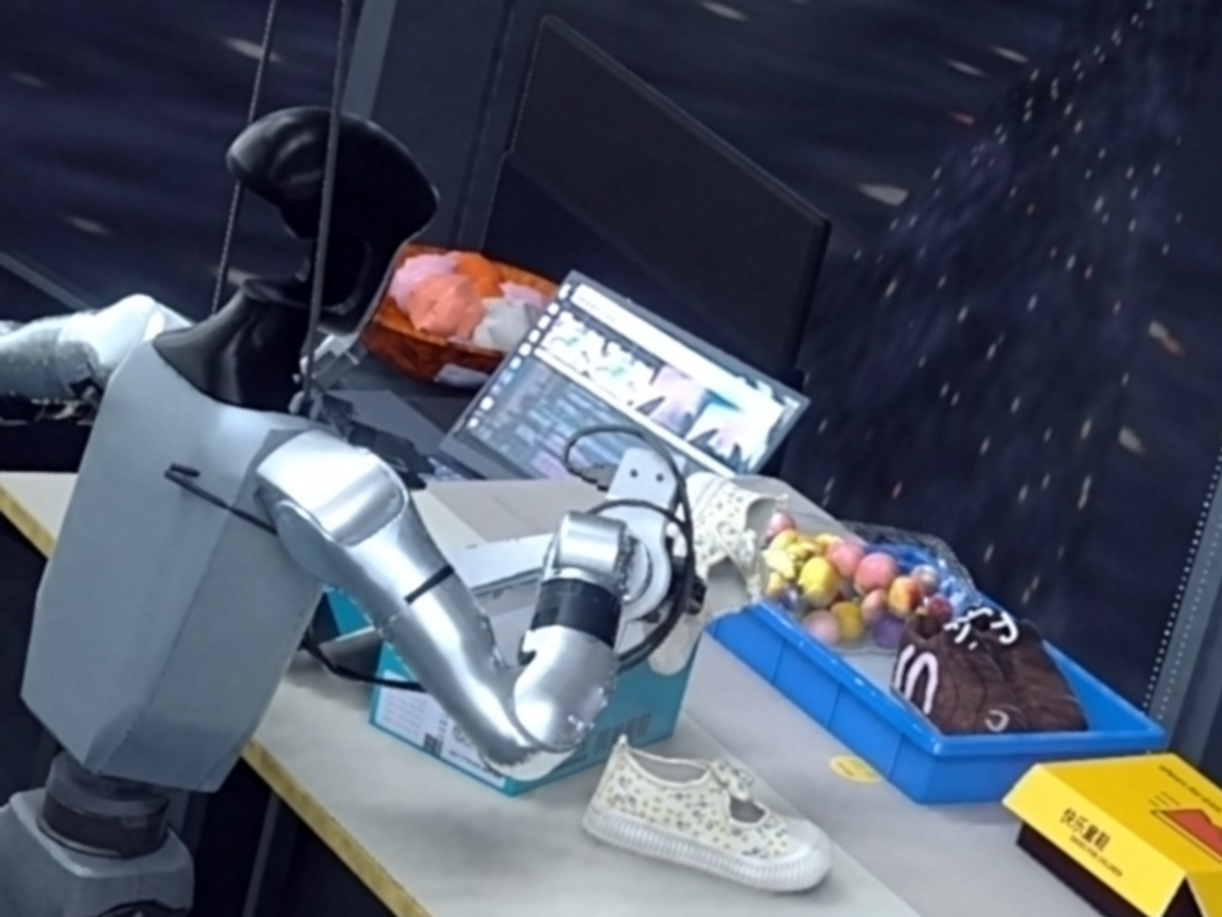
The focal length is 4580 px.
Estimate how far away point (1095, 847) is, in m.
3.490
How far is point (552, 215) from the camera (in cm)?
501.8
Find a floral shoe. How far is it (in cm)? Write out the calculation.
Location: (761, 845)
Edges: (599, 785), (834, 852)
Apparent size = √((834 − 599)² + (852 − 785)²) = 244 px
Actual size ≈ 18.1 cm
Distance = focal length × actual size ÷ apparent size = 4580 × 18.1 ÷ 244 = 339.7 cm
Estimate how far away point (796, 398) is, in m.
4.349
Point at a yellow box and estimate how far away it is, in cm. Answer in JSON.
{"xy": [1170, 878], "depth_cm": 343.3}
